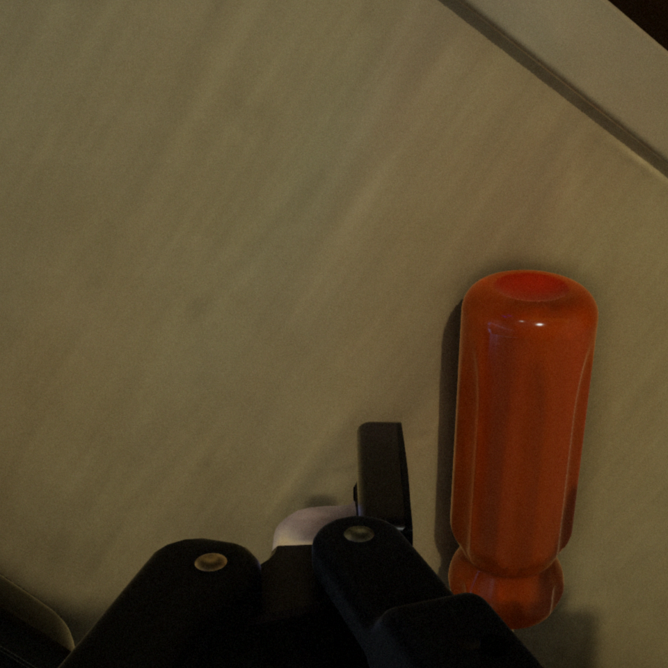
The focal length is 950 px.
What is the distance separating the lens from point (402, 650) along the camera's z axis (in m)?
0.093

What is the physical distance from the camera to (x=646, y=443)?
9.77 inches

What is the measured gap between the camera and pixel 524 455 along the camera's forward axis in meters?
0.209

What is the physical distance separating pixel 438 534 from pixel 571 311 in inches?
3.17

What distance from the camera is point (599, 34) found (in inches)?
7.77

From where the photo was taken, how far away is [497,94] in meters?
0.203

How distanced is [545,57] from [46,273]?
0.373 feet

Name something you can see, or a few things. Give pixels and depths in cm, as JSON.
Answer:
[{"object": "orange screwdriver", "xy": [515, 517], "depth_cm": 21.6}]

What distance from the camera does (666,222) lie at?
0.223 meters

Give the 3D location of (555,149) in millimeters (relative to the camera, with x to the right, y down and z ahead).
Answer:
(49, -41, 211)

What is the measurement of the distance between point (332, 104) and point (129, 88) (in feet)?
0.134

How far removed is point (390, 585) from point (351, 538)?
1.1 centimetres

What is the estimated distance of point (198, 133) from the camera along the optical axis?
197mm

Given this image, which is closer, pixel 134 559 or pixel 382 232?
pixel 382 232

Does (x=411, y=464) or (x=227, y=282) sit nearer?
(x=227, y=282)

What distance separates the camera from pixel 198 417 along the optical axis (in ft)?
0.733

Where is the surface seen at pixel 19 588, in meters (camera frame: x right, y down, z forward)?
(-0.074, 0.060, 0.227)

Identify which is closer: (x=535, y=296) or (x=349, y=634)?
(x=349, y=634)
